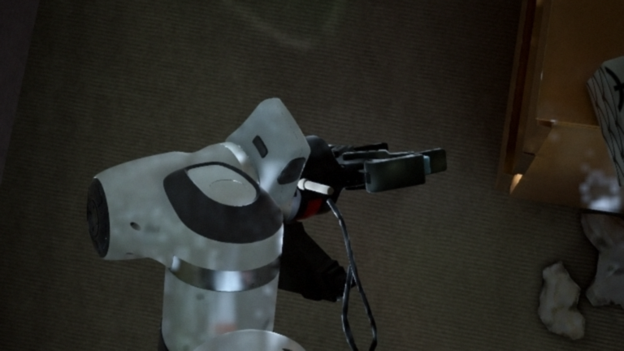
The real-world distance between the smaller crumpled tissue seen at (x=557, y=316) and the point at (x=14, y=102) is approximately 88cm.
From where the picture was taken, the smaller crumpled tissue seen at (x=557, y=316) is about 210cm away.
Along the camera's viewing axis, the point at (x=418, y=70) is 218cm out.
